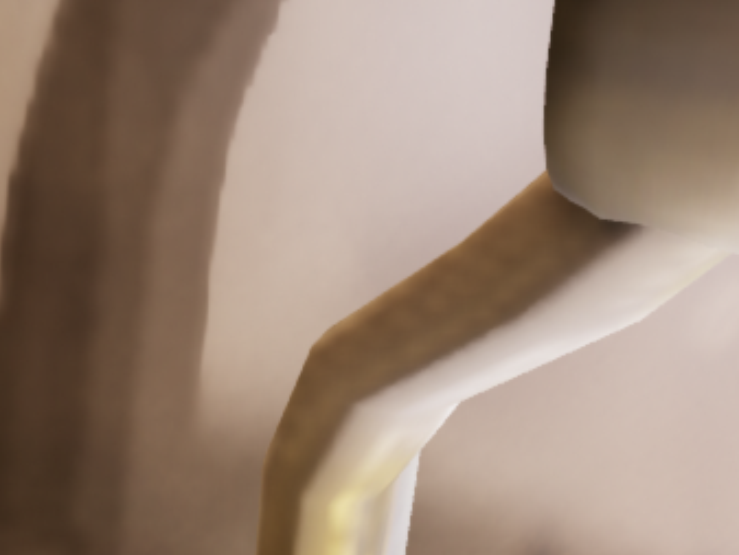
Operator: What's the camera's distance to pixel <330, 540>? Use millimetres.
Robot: 65 millimetres.
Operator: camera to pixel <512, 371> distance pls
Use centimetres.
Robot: 5.7 centimetres.
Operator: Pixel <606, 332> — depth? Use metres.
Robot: 0.055 metres.
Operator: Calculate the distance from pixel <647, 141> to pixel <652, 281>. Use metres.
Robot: 0.010 metres.
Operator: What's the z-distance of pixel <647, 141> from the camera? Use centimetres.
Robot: 4.3 centimetres.
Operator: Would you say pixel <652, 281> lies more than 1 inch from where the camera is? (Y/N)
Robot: Y.
